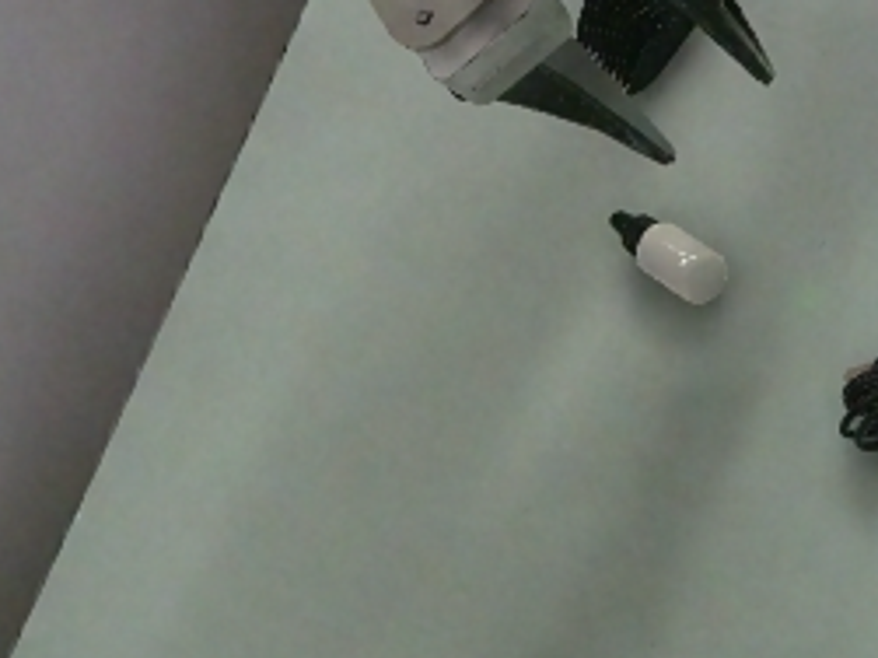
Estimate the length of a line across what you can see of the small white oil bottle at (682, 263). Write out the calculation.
True size ≈ 3.4 cm
Edge pixels: (644, 237), (720, 288)
Size in pixels = √((720 − 644)² + (288 − 237)²) = 92 px
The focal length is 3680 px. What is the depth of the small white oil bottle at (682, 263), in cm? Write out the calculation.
Distance from the camera = focal length × true size ÷ size in pixels = 3680 × 3.4 ÷ 92 = 136.0 cm
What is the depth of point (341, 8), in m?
1.517
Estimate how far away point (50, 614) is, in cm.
154.8
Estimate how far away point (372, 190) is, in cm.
147.9
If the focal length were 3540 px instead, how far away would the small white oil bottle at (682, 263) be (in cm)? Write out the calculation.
Distance from the camera = focal length × true size ÷ size in pixels = 3540 × 3.4 ÷ 92 = 130.8 cm
